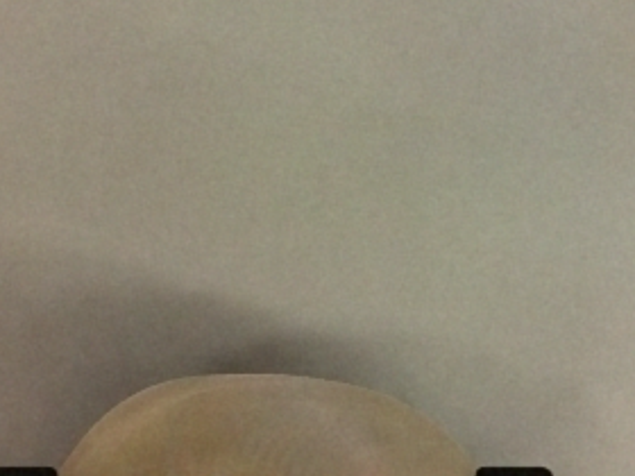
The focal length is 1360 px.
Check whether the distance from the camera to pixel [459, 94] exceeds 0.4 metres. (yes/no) No.
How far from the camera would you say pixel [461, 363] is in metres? 0.189
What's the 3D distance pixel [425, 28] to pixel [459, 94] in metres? 0.011
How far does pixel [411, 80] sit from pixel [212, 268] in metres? 0.041
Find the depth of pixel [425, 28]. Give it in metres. 0.202
